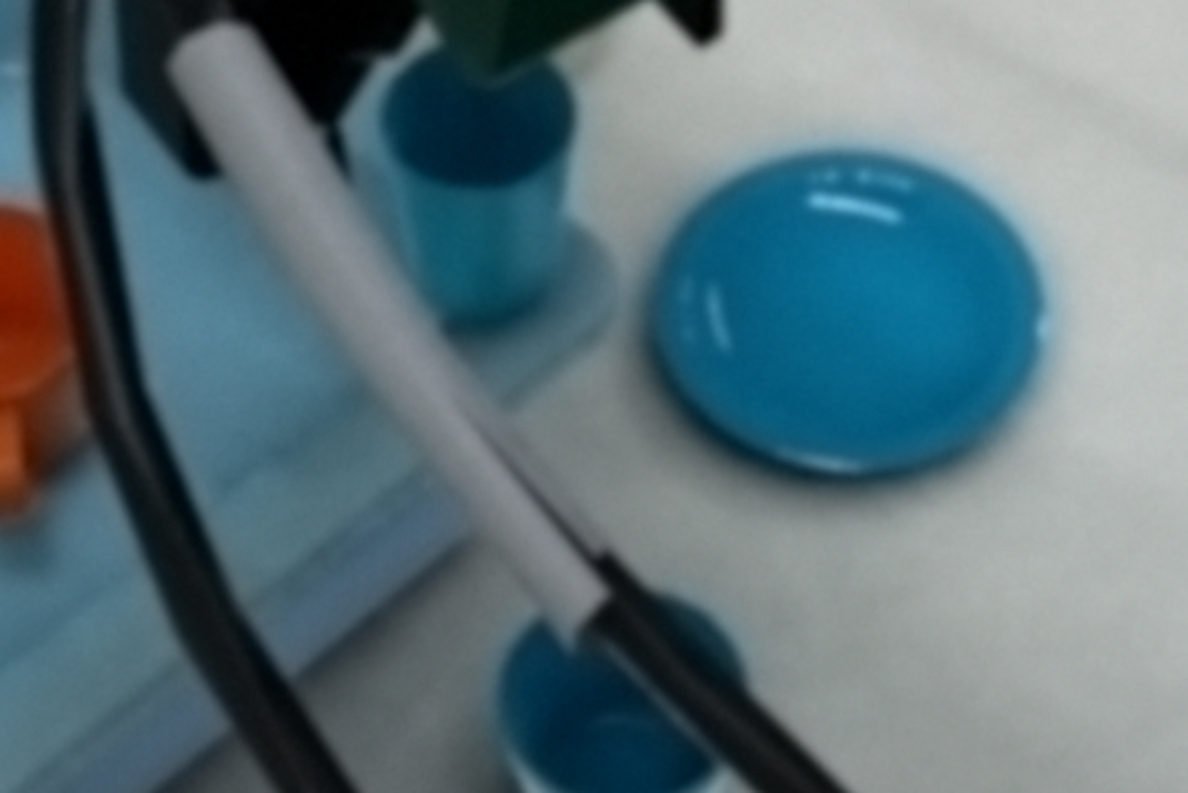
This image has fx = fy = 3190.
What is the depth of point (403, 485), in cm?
68.0
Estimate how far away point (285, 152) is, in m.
0.288
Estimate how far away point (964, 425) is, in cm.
77.3
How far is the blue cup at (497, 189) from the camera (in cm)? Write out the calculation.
Physical size ≈ 3.8 cm
Edges: (391, 175), (565, 198)
Size in the image = √((565 - 391)² + (198 - 175)²) = 176 px
Distance from the camera = focal length · physical size / size in the image = 3190 · 3.8 / 176 = 68.9 cm
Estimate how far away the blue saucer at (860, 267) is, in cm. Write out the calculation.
Physical size ≈ 9.8 cm
Edges: (652, 309), (1045, 309)
Size in the image = 1045 - 652 = 393 px
Distance from the camera = focal length · physical size / size in the image = 3190 · 9.8 / 393 = 79.5 cm
